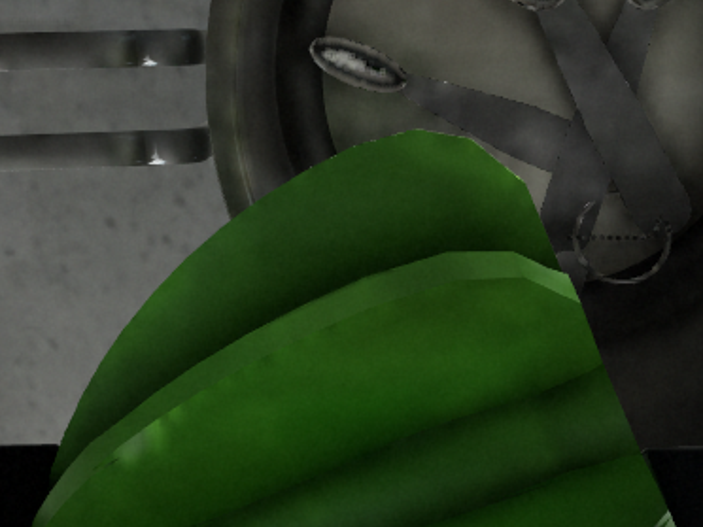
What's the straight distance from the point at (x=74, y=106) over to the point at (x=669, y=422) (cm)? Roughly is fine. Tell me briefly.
The distance is about 20 cm.
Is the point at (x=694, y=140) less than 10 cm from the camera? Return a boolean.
False
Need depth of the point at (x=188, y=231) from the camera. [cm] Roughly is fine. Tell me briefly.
29 cm, roughly.
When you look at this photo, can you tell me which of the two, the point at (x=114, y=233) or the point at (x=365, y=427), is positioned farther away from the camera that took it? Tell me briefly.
The point at (x=114, y=233).
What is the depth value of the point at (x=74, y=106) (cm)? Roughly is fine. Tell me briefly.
It's about 28 cm away.
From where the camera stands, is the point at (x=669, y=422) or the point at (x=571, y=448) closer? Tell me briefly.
The point at (x=571, y=448) is in front.
